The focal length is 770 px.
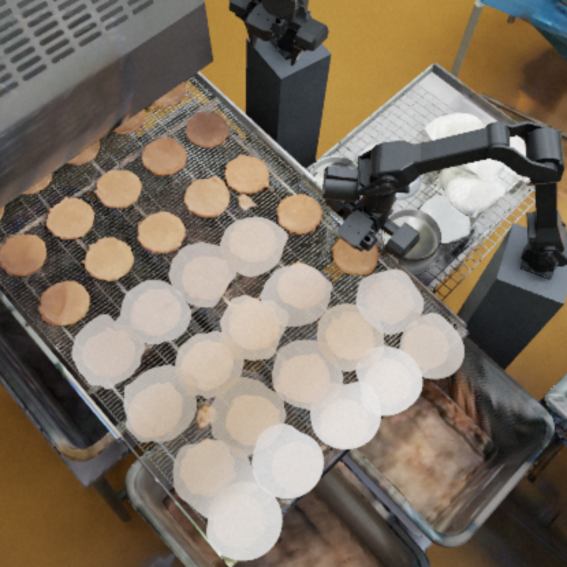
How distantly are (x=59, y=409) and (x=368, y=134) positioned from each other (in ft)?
3.39

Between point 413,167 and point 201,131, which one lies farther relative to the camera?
point 201,131

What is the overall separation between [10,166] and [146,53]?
0.34 meters

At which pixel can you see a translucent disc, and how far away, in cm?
[206, 362], 139.9 cm

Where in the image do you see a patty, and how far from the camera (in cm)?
(157,227), 151.7 cm

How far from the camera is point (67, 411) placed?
1.73m

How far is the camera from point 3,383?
5.778ft

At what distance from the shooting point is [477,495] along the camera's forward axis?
159.4 cm

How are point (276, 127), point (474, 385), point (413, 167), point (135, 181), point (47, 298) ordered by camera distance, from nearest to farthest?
point (413, 167) → point (47, 298) → point (135, 181) → point (474, 385) → point (276, 127)

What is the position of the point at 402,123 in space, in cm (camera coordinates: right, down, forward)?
(32.2, -43.3, 207.1)

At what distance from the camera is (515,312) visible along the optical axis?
1.60 metres

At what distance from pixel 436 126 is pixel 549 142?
811mm

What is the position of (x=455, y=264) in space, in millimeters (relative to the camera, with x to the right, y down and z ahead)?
(425, -47, 1891)

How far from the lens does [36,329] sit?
1.81 metres

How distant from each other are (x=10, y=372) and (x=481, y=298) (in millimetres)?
989

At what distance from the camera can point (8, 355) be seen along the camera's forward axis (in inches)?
66.93

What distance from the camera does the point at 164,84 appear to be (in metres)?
1.59

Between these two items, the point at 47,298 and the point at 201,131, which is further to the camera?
the point at 201,131

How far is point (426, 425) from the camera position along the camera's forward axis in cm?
170.0
